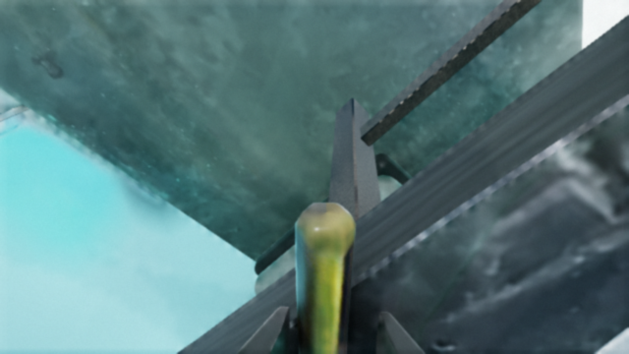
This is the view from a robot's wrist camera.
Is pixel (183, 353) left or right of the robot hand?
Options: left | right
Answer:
left
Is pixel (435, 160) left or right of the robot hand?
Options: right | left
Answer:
right
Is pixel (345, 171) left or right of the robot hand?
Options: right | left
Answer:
right
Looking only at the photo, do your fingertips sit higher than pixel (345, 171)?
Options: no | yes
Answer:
no
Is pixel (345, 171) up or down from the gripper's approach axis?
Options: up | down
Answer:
down
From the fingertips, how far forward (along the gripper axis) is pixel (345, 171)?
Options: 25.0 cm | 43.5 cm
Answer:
43.5 cm
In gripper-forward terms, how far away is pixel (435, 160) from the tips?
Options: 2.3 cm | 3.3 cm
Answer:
2.3 cm
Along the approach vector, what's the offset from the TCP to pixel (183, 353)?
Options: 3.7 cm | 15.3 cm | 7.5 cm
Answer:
3.7 cm
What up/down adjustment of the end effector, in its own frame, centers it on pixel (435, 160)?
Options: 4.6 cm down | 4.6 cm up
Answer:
4.6 cm up
